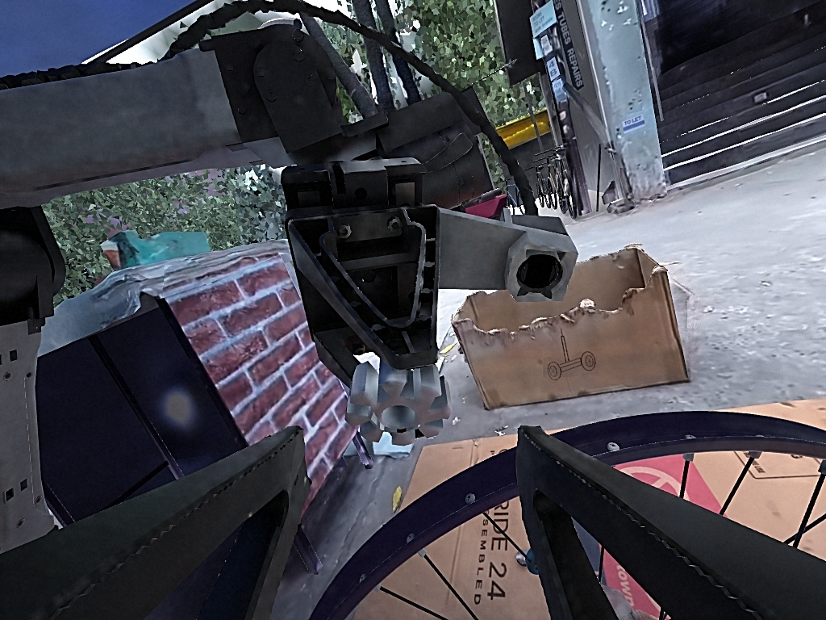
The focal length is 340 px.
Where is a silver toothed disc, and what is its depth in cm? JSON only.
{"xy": [386, 404], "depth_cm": 9.7}
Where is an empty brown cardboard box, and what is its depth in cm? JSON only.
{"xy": [527, 358], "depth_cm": 112.7}
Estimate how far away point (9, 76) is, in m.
0.203
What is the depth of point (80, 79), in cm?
19.3
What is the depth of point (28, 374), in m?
0.252
